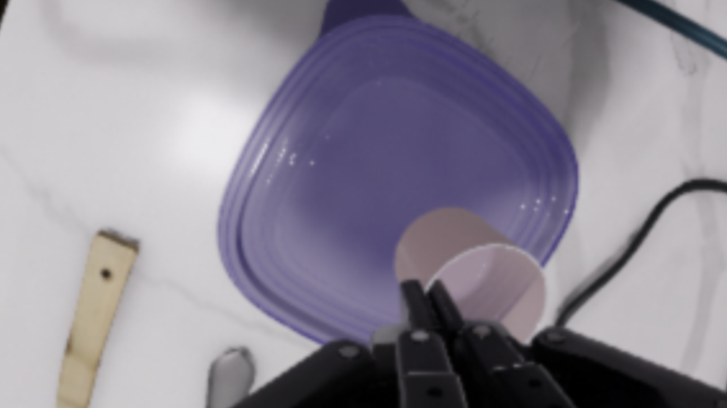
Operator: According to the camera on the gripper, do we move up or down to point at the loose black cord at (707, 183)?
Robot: up
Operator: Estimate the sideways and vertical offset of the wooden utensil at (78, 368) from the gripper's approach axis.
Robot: left by 17.7 cm and down by 7.9 cm
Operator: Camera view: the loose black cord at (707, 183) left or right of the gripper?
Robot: right
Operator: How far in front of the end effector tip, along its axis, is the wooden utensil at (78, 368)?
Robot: 7.4 cm
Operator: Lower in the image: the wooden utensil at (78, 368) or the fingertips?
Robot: the wooden utensil at (78, 368)
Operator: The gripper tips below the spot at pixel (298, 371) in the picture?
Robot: no
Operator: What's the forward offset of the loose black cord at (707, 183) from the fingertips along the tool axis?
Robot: 9.9 cm
